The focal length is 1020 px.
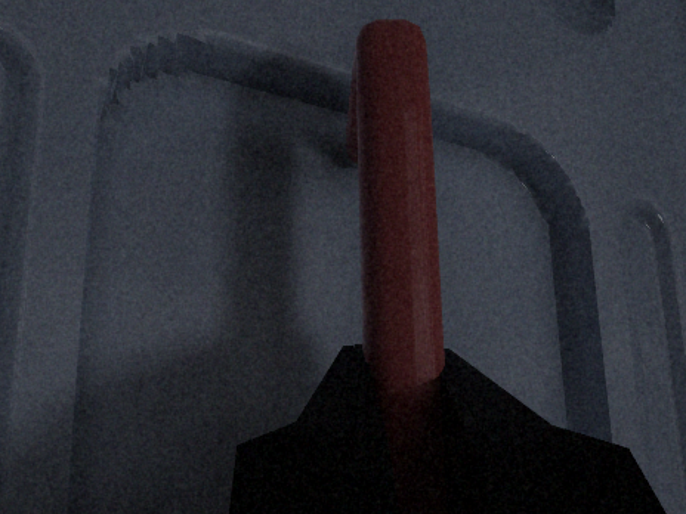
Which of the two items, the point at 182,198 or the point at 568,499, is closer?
the point at 568,499

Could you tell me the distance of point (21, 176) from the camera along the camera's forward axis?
4.65 inches

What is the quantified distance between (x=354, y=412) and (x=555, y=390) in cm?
7.9

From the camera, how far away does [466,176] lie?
16.6cm

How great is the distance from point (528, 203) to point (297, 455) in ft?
0.33

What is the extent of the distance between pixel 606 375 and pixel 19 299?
0.301 ft

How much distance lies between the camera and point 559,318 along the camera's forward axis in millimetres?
167

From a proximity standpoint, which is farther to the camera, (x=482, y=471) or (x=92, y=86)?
(x=92, y=86)

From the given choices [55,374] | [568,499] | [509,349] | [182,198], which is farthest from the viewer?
[509,349]

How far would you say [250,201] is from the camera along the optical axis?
14.2 cm

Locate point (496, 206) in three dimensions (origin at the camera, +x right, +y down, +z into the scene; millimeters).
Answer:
(25, -8, 168)

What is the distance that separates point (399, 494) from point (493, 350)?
0.06m

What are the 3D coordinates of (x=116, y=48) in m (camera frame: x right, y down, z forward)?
(-0.029, -0.027, 0.130)

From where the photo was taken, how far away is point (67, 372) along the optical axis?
0.11 m

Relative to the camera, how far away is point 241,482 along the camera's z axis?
7.8 centimetres

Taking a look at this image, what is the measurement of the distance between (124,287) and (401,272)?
0.04 m

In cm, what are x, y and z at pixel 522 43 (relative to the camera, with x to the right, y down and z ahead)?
(3.0, -3.6, 17.3)

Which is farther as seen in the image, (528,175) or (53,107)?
(528,175)

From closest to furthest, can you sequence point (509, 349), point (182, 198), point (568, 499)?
1. point (568, 499)
2. point (182, 198)
3. point (509, 349)

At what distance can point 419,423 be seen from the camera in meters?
0.10

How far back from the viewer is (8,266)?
11.4cm

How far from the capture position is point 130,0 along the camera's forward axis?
0.436ft
